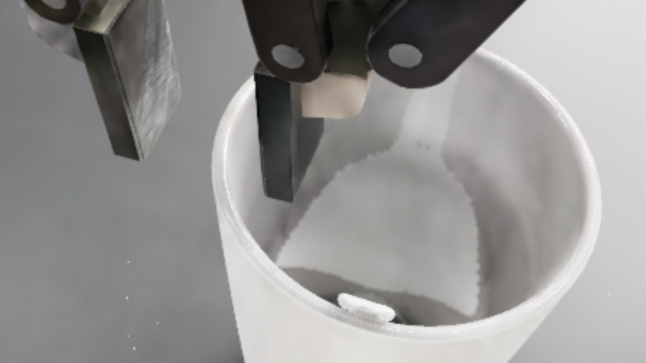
From the camera's viewpoint, the farther of the point at (256,148) and the point at (60,60) is the point at (60,60).
The picture puts the point at (478,228) at a depth of 22cm.
The camera depth at the point at (426,71) is 12cm.
Of the point at (240,321) and the point at (427,244), the one nearer the lens is the point at (240,321).
